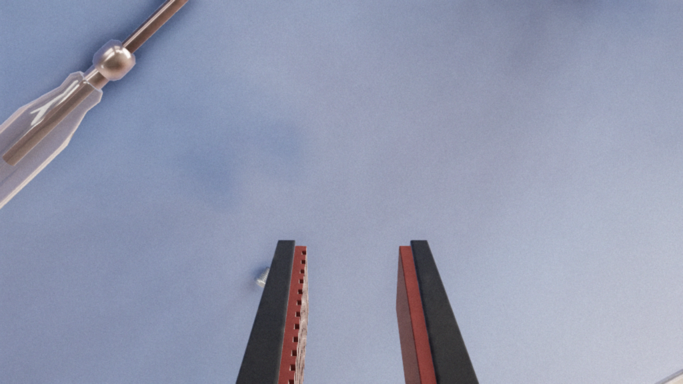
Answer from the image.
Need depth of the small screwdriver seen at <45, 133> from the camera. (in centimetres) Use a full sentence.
The distance from the camera to the small screwdriver seen at <45, 133> comes out to 14.3cm.

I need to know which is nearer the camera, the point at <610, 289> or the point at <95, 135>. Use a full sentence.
When the point at <610, 289> and the point at <95, 135> are compared by distance to the camera, the closer is the point at <95, 135>.

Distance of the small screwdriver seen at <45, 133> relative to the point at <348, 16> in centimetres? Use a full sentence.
The distance separating the point at <348, 16> and the small screwdriver seen at <45, 133> is roughly 8.7cm.

